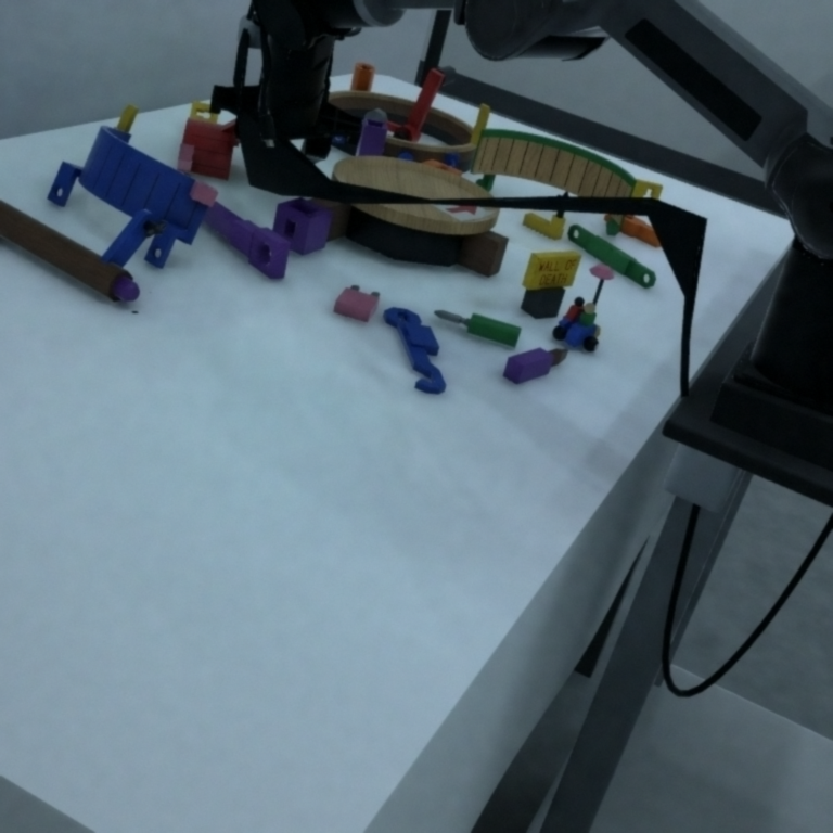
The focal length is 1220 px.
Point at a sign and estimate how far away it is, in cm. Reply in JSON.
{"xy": [542, 271], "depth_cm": 106.6}
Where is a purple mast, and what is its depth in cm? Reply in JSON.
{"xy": [236, 228], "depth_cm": 104.5}
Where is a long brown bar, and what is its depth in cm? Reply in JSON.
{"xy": [75, 264], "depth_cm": 91.7}
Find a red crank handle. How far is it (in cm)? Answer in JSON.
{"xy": [412, 129], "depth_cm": 144.5}
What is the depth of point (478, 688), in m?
0.66
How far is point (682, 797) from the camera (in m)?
1.32
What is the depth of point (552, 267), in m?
1.07
